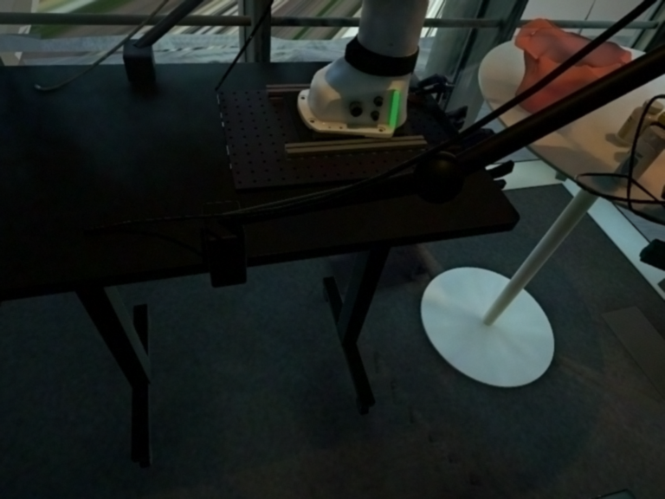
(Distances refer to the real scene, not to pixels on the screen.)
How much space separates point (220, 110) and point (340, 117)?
0.255 meters

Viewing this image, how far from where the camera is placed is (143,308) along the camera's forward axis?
159.6cm

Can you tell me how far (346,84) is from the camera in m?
0.772

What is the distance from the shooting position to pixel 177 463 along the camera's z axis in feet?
4.577

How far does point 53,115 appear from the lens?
0.809 m

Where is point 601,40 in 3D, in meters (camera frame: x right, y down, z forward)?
(0.190, -0.148, 0.303)

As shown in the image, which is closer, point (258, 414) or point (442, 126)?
point (442, 126)

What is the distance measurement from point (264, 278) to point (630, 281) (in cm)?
183.3

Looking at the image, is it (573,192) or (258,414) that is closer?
(258,414)

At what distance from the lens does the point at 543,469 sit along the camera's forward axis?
1.530 m

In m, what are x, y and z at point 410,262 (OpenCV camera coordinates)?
(0.377, 0.060, 2.066)

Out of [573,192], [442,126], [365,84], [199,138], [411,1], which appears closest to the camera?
[411,1]

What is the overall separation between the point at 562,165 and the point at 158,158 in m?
0.803

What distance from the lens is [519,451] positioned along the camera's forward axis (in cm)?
156.0

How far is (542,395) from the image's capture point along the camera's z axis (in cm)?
171.3

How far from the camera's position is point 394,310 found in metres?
1.879

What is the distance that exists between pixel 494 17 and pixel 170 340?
1.833m

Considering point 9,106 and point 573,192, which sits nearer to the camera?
point 9,106

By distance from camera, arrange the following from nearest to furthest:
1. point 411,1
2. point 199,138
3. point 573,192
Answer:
point 411,1 → point 199,138 → point 573,192

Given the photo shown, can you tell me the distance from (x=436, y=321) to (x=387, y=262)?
1.210ft

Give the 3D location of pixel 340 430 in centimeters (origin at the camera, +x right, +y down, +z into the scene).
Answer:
(2.9, 64.5, 152.5)

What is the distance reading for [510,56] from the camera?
122.8 centimetres

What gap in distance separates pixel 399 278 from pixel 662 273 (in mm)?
1422
